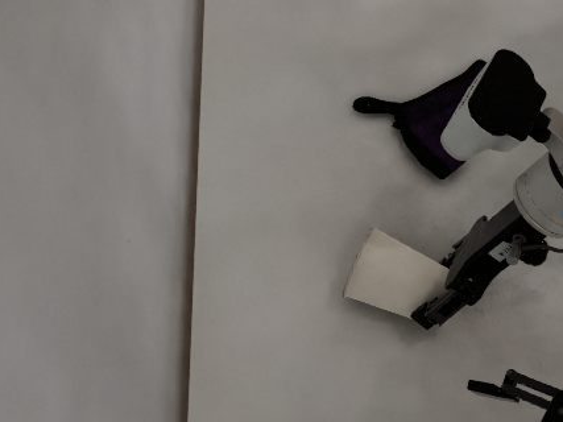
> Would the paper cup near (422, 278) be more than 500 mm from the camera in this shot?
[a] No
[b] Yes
[b]
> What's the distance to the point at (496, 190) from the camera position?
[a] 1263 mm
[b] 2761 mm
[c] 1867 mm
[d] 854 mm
[d]
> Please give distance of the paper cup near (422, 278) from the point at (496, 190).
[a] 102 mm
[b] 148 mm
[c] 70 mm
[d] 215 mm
[b]
